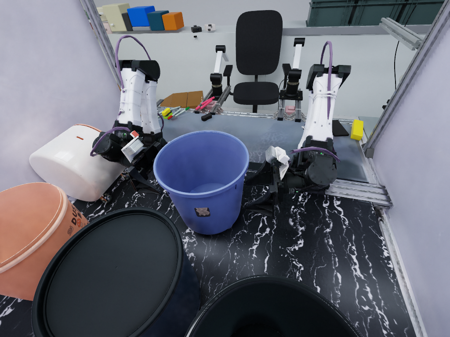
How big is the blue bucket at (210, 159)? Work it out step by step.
Actual size ≈ 30.0 cm
Edges: (189, 227), (207, 130)
Apparent size = √((207 - 189)² + (227 - 130)²) = 99 px
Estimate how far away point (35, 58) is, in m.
0.641
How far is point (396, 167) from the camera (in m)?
0.690
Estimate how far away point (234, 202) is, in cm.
52.6
